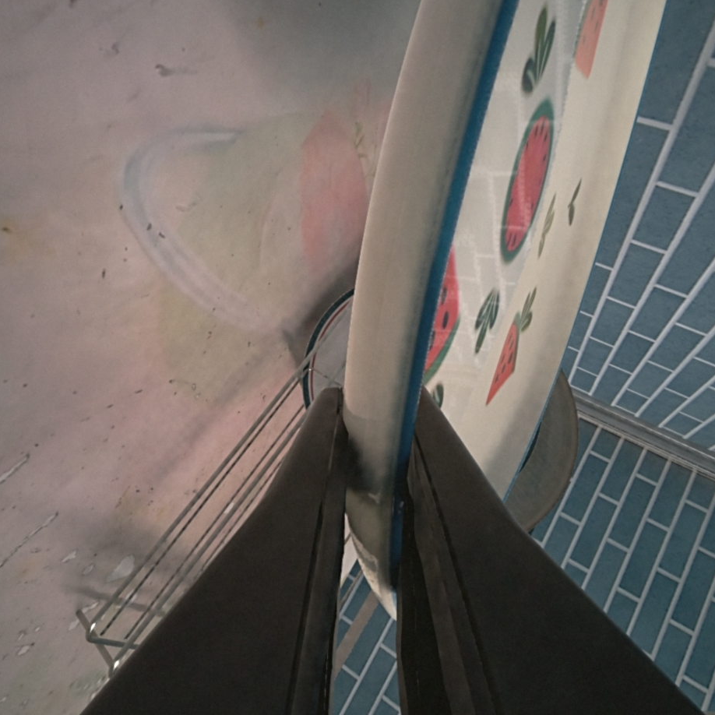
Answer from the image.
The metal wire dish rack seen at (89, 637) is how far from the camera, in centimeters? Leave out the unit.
29.9
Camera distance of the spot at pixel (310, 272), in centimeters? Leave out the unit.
38.4
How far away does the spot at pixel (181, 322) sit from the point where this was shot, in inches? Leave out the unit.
11.5
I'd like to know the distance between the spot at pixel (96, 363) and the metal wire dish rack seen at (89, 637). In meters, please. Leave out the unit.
0.158
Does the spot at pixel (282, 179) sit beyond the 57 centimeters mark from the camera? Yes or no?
no
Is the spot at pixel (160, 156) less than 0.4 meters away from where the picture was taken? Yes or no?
yes
